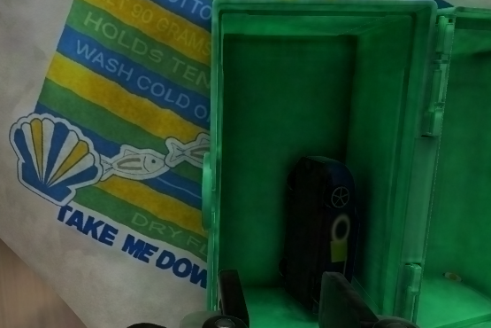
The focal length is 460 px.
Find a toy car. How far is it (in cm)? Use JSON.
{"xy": [311, 244], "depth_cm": 20.8}
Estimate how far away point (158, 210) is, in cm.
23.6
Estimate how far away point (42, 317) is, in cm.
130.2
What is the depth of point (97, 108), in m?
0.224
